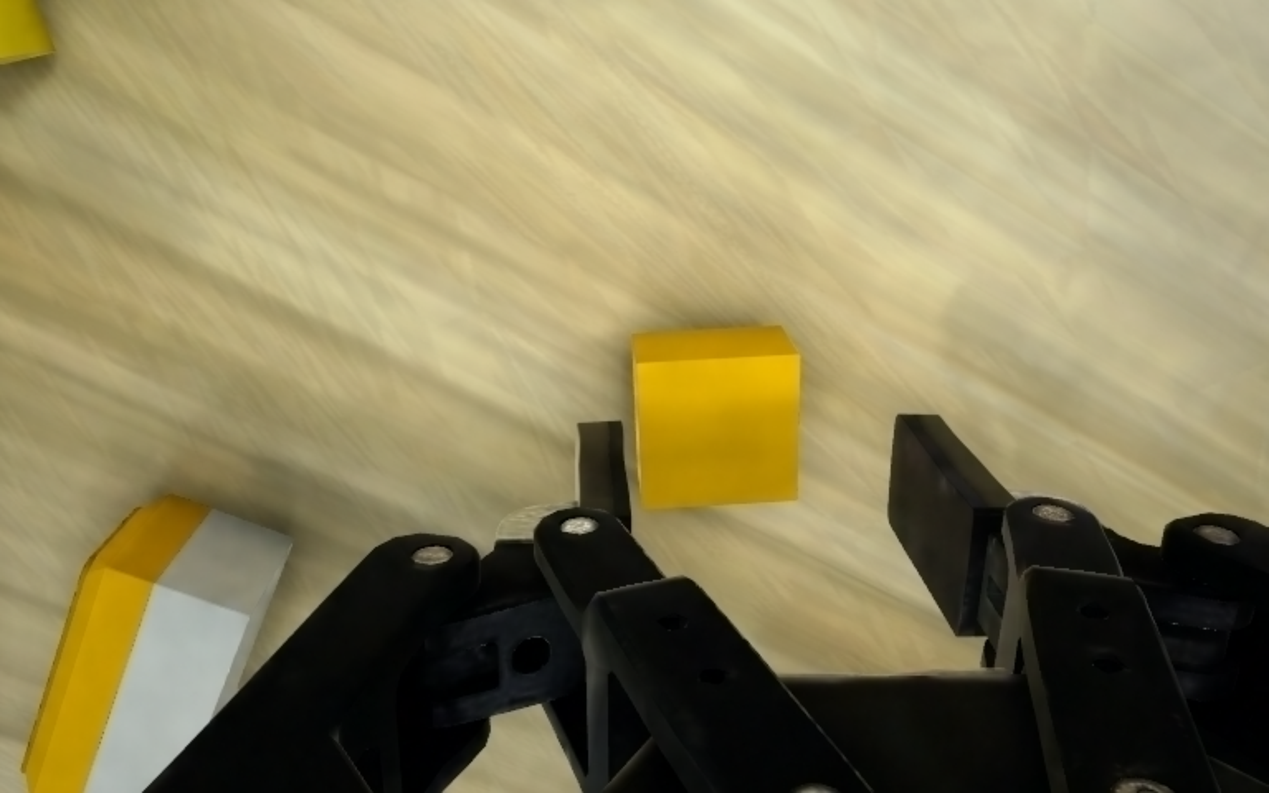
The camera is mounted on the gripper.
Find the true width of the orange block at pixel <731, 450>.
About 0.032 m.
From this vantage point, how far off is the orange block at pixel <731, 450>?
That's 0.193 m.
